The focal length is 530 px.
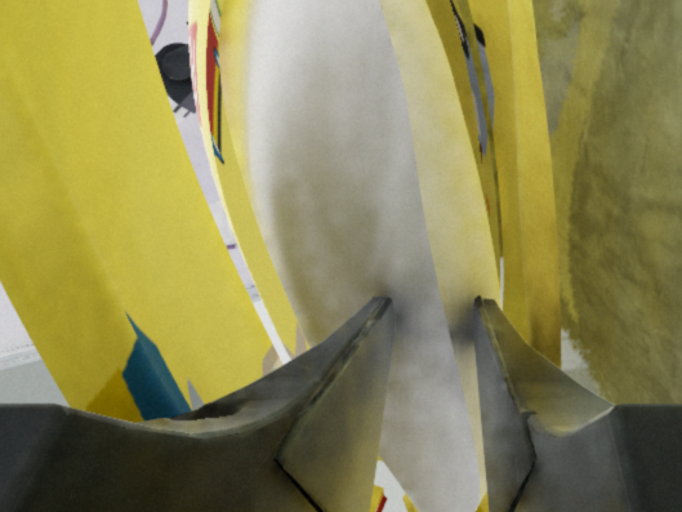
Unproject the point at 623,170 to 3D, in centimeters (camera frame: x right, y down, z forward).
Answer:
(6.7, -2.0, 11.3)

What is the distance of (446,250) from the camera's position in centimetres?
12.8

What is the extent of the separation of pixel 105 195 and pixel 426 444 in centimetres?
12.7

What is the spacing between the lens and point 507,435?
8.2 centimetres

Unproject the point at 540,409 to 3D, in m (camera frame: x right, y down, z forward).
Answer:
(0.028, 0.021, 0.068)

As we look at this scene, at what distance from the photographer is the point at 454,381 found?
15.0 centimetres

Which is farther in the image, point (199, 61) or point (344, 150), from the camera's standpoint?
point (199, 61)

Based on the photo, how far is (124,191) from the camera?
0.128 m

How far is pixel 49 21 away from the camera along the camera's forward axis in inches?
3.60

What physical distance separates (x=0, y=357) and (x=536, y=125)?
1.262 m

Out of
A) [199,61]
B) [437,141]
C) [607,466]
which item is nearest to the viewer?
[607,466]

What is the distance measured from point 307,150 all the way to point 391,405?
0.301 feet

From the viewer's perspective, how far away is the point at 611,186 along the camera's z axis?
0.395ft

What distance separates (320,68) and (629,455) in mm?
115

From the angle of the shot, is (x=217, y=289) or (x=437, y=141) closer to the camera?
(x=437, y=141)

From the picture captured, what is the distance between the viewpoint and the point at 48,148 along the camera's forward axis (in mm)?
83

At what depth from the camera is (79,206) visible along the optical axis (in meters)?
0.092
